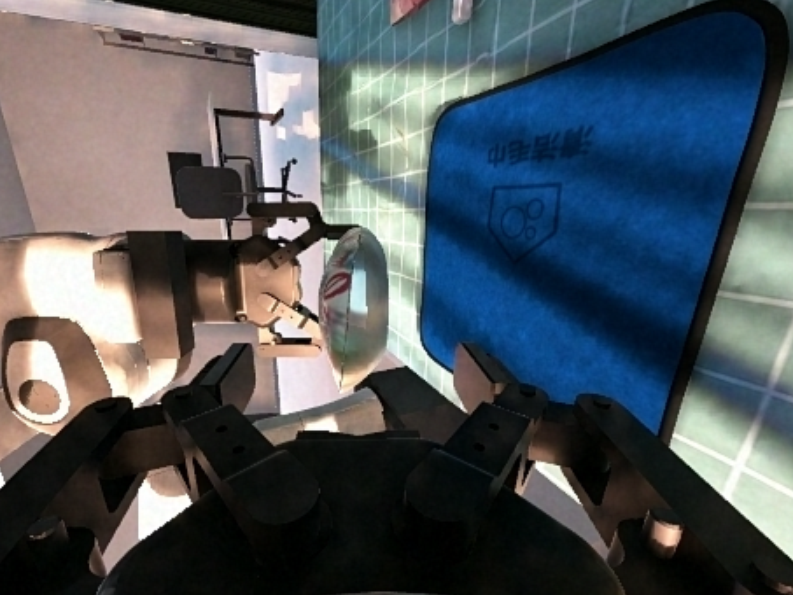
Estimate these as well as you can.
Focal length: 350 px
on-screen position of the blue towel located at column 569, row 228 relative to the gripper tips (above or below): above
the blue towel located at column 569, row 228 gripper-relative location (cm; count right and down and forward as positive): (+17, -4, +13)
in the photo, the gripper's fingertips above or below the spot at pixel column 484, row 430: above
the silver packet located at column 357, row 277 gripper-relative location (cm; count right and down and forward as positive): (+0, -3, +3)
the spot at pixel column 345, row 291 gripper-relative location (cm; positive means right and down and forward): (+0, -2, +3)
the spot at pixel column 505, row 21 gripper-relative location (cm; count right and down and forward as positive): (+14, -21, +23)
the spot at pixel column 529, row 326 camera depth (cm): 31
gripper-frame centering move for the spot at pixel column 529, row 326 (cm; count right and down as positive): (+16, +4)
